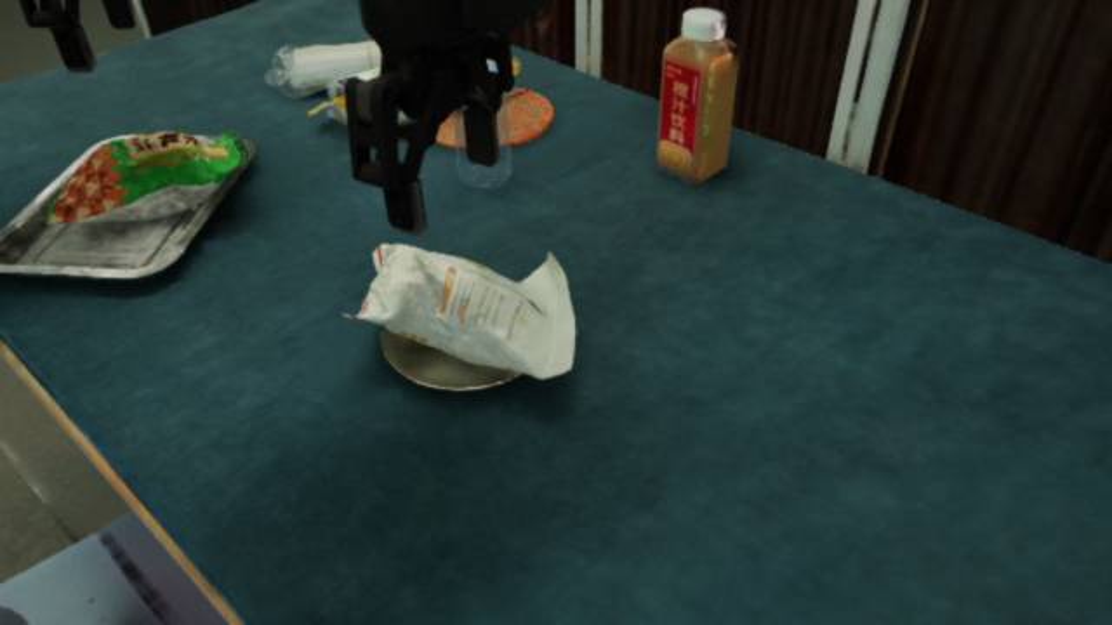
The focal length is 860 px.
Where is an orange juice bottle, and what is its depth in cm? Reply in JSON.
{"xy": [704, 80], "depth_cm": 79.3}
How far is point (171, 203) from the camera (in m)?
0.818
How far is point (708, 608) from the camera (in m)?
0.498
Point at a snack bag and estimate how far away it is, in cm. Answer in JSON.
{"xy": [120, 193], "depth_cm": 79.8}
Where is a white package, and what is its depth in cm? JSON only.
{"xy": [433, 287], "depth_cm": 62.9}
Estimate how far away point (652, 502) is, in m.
0.557
